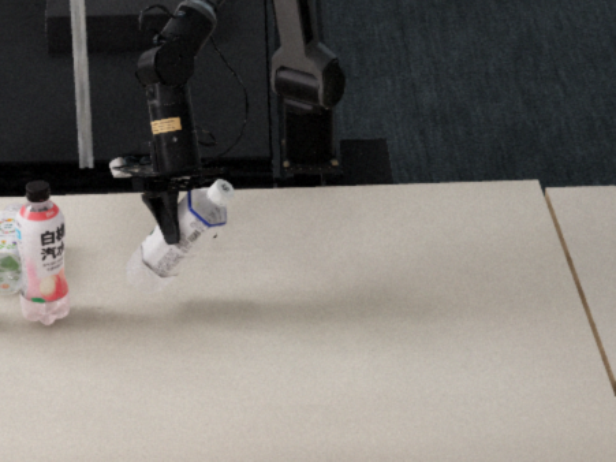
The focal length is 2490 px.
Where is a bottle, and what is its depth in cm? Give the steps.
Position in the image: (44, 261)
Edge pixels: (22, 261), (64, 259)
Apparent size = √((64 − 22)² + (261 − 259)²) = 42 px
Physical size ≈ 5.6 cm
Depth = focal length × physical size / apparent size = 2490 × 5.6 / 42 = 332.0 cm
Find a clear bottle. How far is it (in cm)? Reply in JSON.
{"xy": [197, 227], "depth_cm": 327.0}
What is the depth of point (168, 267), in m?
3.321
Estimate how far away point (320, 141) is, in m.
3.634
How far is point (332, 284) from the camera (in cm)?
342.6
